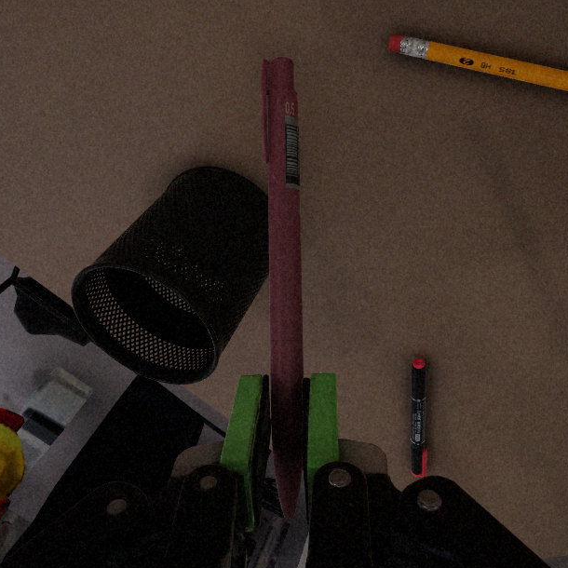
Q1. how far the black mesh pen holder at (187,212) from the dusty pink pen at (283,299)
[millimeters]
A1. 138 mm

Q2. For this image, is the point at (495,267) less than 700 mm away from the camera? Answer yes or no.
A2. yes

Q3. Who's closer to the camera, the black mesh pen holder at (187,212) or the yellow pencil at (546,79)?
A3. the yellow pencil

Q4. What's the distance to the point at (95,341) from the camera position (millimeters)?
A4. 292 mm

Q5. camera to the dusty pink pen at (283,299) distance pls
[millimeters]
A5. 157 mm

